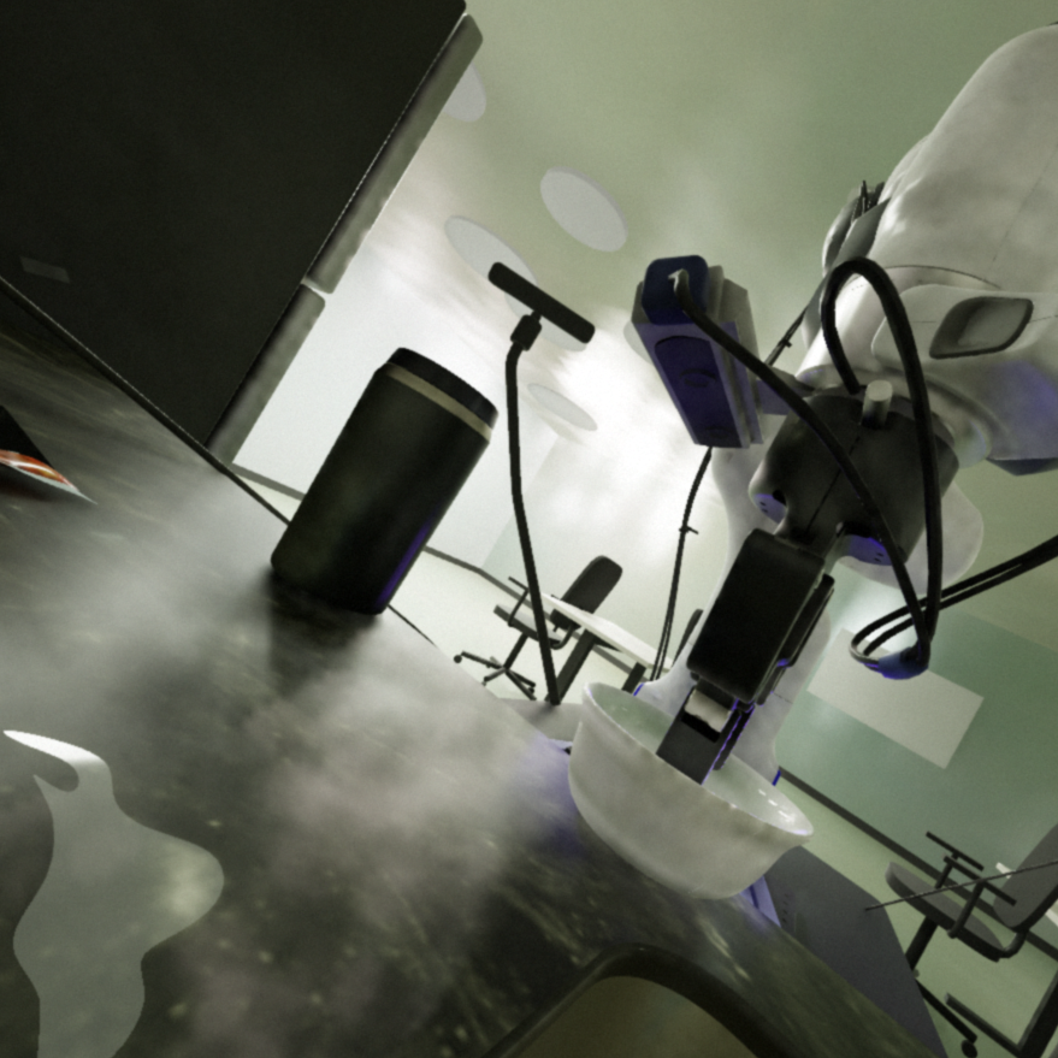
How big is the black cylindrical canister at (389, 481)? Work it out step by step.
Real span ≈ 14.5 cm
Edge pixels: (323, 600), (441, 391)
Span in pixels = √((441 − 323)² + (600 − 391)²) = 240 px
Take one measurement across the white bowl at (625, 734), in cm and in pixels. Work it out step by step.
Real span ≈ 9.3 cm
Edge pixels: (573, 741), (770, 867)
Span in pixels = √((770 − 573)² + (867 − 741)²) = 234 px
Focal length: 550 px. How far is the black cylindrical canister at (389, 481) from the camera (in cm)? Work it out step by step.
Distance from the camera = focal length × real span ÷ span in pixels = 550 × 14.5 ÷ 240 = 33.2 cm
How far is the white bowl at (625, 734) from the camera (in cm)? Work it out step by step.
Distance from the camera = focal length × real span ÷ span in pixels = 550 × 9.3 ÷ 234 = 21.9 cm
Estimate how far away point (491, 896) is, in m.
0.16
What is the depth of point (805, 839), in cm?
21.7
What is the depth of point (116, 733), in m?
0.14
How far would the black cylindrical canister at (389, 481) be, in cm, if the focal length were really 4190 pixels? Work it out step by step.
Distance from the camera = focal length × real span ÷ span in pixels = 4190 × 14.5 ÷ 240 = 253.1 cm
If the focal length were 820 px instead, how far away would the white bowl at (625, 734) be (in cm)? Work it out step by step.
Distance from the camera = focal length × real span ÷ span in pixels = 820 × 9.3 ÷ 234 = 32.6 cm
